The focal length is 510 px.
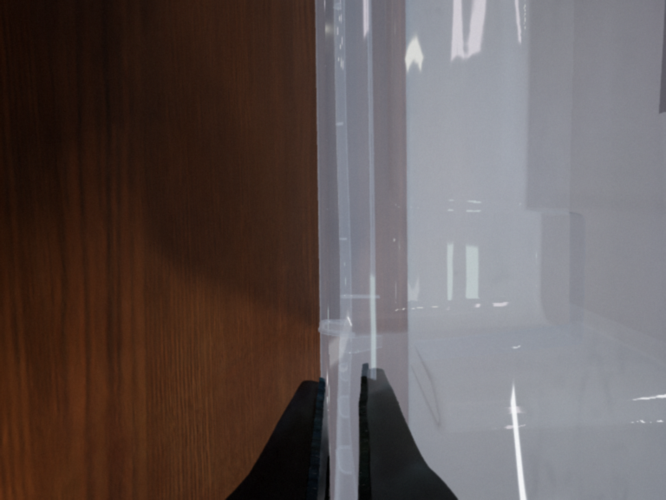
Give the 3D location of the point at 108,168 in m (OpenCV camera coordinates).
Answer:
(-0.079, -0.028, 0.179)

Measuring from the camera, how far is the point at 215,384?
238 mm

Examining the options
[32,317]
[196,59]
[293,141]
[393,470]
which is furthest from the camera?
[293,141]

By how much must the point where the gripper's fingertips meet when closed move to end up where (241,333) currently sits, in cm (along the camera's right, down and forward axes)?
(-4.7, 1.3, 15.8)

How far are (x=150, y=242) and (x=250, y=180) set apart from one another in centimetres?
7.7

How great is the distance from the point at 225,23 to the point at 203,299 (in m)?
0.129

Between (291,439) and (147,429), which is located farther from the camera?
(147,429)

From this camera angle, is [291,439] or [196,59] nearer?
[291,439]

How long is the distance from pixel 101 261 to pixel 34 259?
0.025 metres

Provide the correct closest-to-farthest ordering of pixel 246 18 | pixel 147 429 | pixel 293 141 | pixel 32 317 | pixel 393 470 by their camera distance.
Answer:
pixel 393 470, pixel 32 317, pixel 147 429, pixel 246 18, pixel 293 141

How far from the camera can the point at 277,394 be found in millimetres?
292

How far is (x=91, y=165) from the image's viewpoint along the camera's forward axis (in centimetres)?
17.3

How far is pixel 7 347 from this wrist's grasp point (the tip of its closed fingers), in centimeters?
10.6

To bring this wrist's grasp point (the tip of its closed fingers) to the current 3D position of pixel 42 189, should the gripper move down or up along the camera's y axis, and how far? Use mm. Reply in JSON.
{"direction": "up", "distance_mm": 48}

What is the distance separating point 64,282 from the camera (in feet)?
0.538

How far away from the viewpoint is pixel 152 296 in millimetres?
200

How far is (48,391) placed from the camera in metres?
0.159

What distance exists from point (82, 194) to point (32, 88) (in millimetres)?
35

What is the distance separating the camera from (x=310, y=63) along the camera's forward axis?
1.063 feet

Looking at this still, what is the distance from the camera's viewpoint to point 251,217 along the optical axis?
0.866 feet

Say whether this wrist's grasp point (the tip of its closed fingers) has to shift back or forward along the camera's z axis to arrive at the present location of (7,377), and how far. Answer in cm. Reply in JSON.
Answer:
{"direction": "forward", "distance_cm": 4.7}

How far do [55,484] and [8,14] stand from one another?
0.142m

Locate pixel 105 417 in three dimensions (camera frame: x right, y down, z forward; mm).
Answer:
(-80, 59, 180)

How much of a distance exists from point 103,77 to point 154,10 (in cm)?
4.1

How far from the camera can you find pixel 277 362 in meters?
0.292

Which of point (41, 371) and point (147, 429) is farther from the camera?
point (147, 429)

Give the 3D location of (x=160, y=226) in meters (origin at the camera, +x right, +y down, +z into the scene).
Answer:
(-0.068, -0.009, 0.204)
